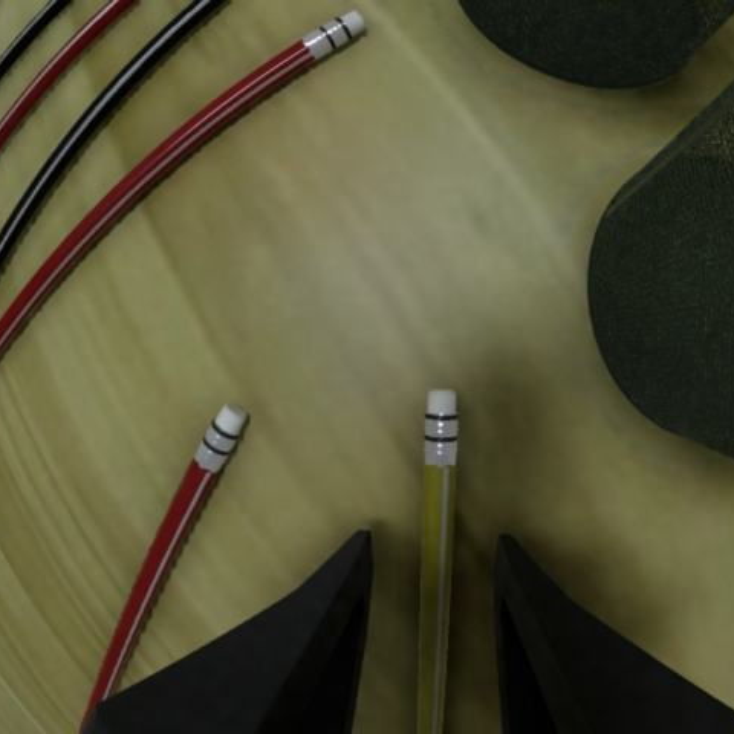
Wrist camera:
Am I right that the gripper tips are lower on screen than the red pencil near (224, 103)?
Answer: Yes.
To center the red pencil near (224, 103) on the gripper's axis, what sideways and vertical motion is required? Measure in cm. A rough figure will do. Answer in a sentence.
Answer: You'd move 6 cm left and 11 cm up.
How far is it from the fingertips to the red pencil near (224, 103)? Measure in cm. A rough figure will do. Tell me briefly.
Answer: Roughly 13 cm.
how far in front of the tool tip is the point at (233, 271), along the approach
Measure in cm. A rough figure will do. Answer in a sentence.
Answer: The point at (233, 271) is 3 cm ahead.
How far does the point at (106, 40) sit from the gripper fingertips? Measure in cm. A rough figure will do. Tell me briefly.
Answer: 20 cm in a straight line.
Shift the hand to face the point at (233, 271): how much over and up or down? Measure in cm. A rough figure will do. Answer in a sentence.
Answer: It needs 5 cm left and 6 cm up.
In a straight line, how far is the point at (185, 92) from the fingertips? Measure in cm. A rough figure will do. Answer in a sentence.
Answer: I'd put it at 15 cm.
